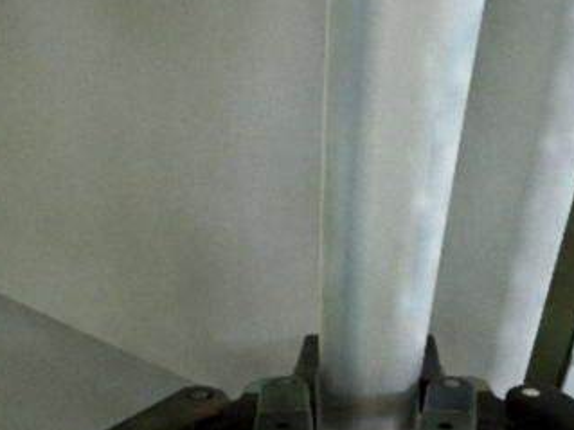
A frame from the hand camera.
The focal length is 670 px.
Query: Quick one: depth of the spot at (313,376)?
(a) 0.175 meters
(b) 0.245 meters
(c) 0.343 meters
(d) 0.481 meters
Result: a
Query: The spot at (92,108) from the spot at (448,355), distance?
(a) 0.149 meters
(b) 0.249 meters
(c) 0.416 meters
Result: a
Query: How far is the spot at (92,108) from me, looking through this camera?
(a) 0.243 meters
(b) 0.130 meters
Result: a
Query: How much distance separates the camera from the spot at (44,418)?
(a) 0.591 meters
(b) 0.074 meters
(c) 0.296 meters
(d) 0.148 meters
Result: a
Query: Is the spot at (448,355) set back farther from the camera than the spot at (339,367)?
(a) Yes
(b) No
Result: a
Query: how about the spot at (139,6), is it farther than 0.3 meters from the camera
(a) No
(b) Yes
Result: a
